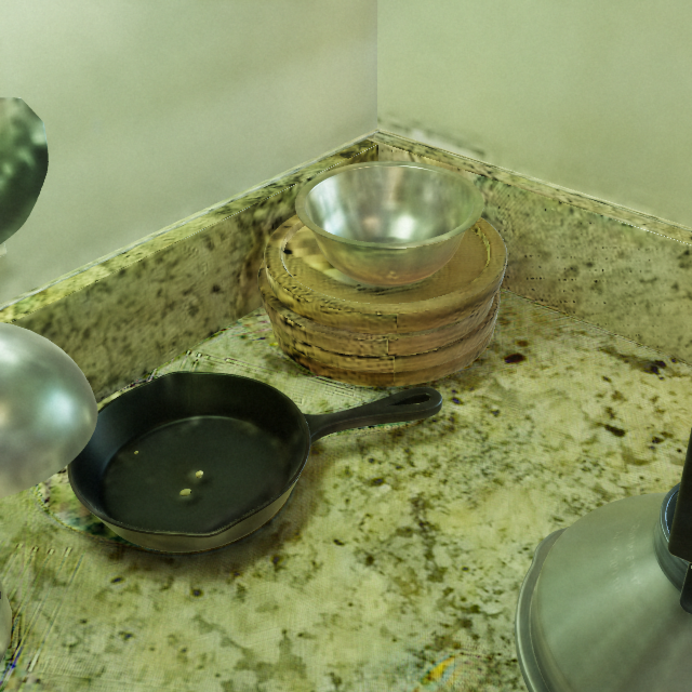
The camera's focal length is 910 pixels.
> What distance is the small black frying pan at <215, 470> from the camera at? Round it. Answer in a sentence.
In camera coordinates, the small black frying pan at <215, 470> has a depth of 62 centimetres.
> The small black frying pan at <215, 470> and pixel <464, 347>: distance? Round it. Answer in a sentence.
Measured in 3D, the distance from the small black frying pan at <215, 470> to pixel <464, 347> is 21 centimetres.
> Quick one: depth of the bowl at <354, 220>? Round it. Tell me briefly.
The bowl at <354, 220> is at a depth of 73 centimetres.
